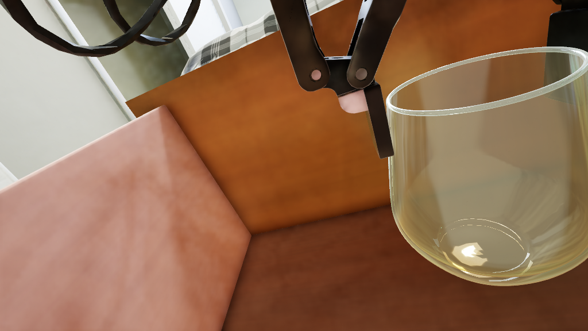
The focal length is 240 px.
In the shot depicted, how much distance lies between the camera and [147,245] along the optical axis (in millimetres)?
150

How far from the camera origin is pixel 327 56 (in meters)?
0.170

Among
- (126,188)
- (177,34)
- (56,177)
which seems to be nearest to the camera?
(56,177)

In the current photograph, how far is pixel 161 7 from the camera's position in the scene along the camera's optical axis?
0.138m

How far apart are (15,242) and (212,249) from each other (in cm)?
12.3

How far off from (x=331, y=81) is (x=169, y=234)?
14.9 centimetres

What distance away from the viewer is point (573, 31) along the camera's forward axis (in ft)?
0.308

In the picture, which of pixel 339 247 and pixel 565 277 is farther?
pixel 339 247

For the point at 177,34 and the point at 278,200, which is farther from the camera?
the point at 278,200

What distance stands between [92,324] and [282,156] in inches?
6.21

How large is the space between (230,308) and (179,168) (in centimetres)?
12.7

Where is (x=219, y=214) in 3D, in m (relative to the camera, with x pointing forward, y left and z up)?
(0.227, 0.072, -0.046)

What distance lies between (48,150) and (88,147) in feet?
2.918

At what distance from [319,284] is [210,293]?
8.7 cm

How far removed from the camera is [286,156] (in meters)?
0.215

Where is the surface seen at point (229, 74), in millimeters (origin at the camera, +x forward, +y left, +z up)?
(182, 50, 70)

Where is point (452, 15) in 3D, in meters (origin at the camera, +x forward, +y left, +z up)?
(0.151, -0.101, 0.096)

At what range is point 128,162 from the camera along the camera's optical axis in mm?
153

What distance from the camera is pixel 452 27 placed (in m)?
0.154

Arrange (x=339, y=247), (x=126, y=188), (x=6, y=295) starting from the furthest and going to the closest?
(x=339, y=247) → (x=126, y=188) → (x=6, y=295)

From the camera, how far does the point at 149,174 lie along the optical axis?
0.165m

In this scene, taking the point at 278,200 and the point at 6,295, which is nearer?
the point at 6,295

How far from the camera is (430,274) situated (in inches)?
6.46
